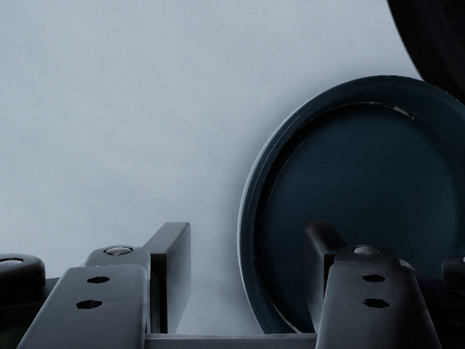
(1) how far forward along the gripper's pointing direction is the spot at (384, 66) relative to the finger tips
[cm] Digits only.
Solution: 8.7
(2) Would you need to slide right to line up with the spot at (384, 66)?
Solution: Yes
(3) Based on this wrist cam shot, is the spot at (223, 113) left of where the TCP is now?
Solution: Yes
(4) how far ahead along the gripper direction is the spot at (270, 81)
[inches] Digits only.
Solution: 2.8
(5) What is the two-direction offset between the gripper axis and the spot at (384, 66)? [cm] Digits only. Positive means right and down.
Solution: [6.0, -6.2]
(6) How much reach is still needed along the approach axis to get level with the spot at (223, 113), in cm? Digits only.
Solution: 6.6
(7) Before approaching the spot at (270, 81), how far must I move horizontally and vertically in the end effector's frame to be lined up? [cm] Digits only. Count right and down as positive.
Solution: [0.8, -5.4]
